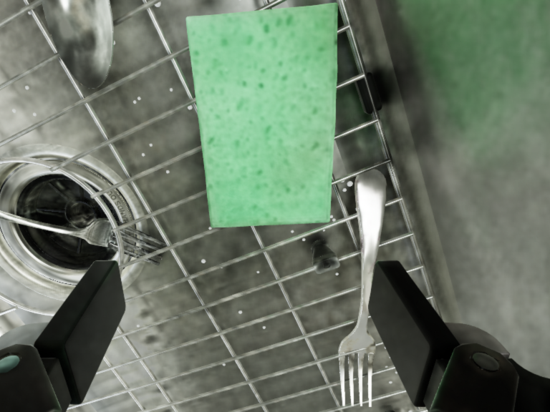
Along the viewing direction, how far away is the wire grid near [370, 95] in cm? Reply in plain English.
20.7 cm, roughly.
The green sponge near [256, 119] is how far from the camera in cm? Reply in plain English.
Roughly 19.2 cm.
What depth would a depth sensor at the camera report for the spoon near [67, 26] in cm? Reply in plain English.
Roughly 18.1 cm.
How far is the wire grid near [370, 95] to the steel fork near [367, 217] in cm? Reply in plain English.
About 7.5 cm.
